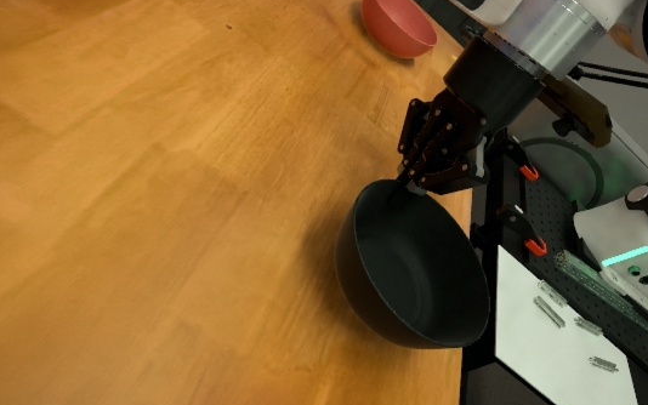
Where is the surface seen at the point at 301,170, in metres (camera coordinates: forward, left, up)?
(0.501, 0.025, 0.037)

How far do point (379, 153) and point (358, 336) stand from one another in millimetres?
287

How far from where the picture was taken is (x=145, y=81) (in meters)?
0.436

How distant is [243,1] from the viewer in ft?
2.060

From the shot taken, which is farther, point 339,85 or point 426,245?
point 339,85

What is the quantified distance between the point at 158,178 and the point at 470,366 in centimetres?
50.1

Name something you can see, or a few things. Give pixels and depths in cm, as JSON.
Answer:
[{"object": "clamp", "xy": [509, 147], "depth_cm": 83.8}, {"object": "pink bowl", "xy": [390, 24], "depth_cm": 77.1}, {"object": "black bowl", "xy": [394, 286], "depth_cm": 44.5}]

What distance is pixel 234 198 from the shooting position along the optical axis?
421 mm

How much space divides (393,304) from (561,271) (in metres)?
0.428

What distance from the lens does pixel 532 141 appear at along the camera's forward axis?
0.896 metres

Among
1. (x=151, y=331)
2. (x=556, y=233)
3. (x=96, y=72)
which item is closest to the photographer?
(x=151, y=331)

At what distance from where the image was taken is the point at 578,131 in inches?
15.70

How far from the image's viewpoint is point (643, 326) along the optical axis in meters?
0.781

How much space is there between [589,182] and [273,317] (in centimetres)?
81.1

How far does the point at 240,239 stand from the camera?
0.399 m

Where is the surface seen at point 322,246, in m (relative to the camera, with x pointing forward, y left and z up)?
(0.454, 0.002, -0.046)

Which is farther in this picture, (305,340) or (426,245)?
(426,245)

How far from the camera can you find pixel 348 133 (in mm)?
601
